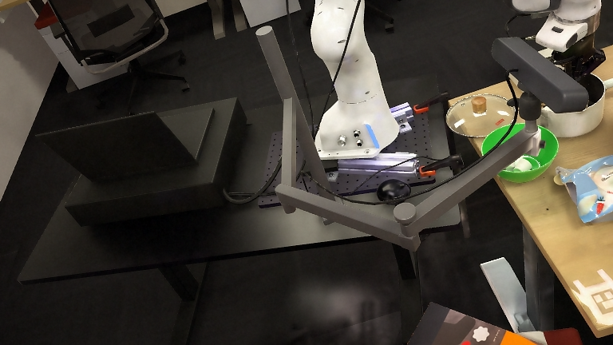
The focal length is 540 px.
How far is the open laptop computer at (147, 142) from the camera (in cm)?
143.2
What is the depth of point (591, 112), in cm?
119.5
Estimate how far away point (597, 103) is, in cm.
118.9
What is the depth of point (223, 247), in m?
1.35
